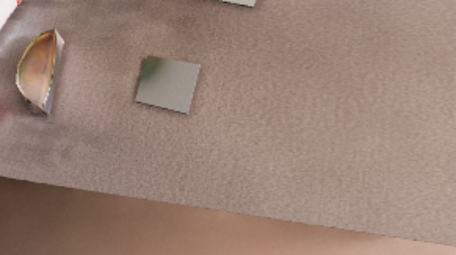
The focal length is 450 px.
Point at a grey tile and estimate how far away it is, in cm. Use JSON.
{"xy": [154, 91], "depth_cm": 73.1}
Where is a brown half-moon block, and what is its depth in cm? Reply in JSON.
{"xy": [39, 60], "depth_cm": 72.2}
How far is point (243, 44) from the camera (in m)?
0.760
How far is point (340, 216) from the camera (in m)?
0.653
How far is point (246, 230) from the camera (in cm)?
138.7
